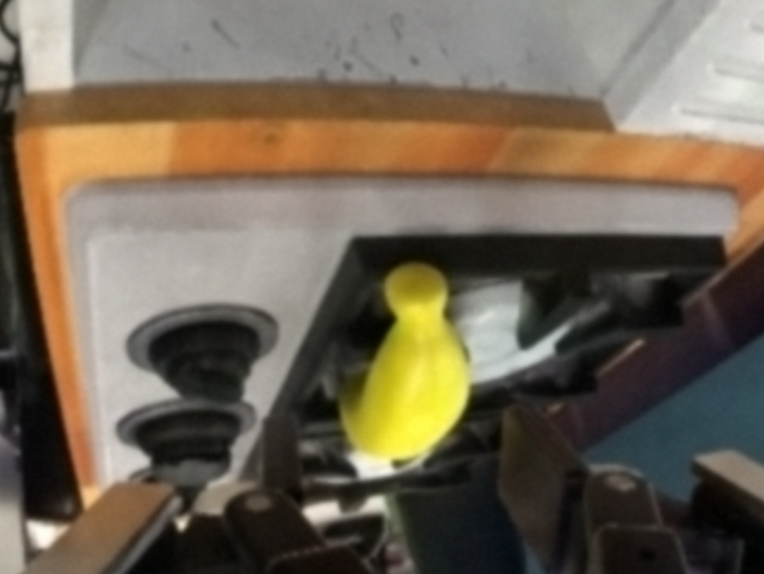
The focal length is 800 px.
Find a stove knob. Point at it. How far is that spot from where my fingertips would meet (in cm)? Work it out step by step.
Where the fingertips would meet: pixel (399, 442), depth ≈ 17.2 cm
Stove knob: pixel (174, 437), depth ≈ 30.8 cm
Forward = object depth - fingertip depth = 30.8 - 17.2 = 13.6 cm
Right of the fingertips ≈ -7.3 cm
Down from the fingertips ≈ 1.3 cm
Total distance = sqrt(forward^2 + right^2 + down^2) = sqrt(13.6^2 + (-7.3)^2 + 1.3^2) = 15.5 cm
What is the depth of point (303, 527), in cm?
11.5
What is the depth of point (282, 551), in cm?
10.8
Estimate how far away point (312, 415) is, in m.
0.29
